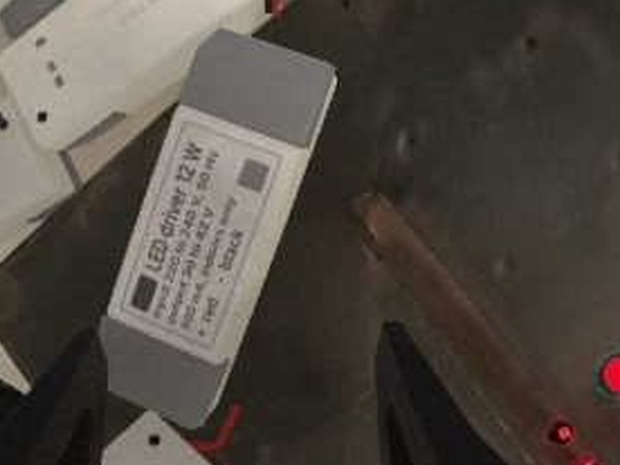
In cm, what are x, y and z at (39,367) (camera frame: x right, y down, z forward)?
(-7.8, 4.2, 16.9)

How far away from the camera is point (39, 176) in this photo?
0.487 feet

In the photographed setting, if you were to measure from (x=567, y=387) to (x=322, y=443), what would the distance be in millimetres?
66

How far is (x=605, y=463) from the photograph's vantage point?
154 mm

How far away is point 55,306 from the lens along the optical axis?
166 millimetres

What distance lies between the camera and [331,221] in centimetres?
15.6

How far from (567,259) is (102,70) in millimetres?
126

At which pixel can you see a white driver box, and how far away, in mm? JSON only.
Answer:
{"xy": [192, 261], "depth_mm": 137}

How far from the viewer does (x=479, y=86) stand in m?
0.149

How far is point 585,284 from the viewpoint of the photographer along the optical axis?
15.0 cm

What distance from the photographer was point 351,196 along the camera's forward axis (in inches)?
6.09

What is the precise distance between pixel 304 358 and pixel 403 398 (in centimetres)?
6.5

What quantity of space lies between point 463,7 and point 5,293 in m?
0.150

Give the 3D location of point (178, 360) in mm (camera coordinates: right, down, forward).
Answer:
(-30, 30, 139)

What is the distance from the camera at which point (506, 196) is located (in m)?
0.151
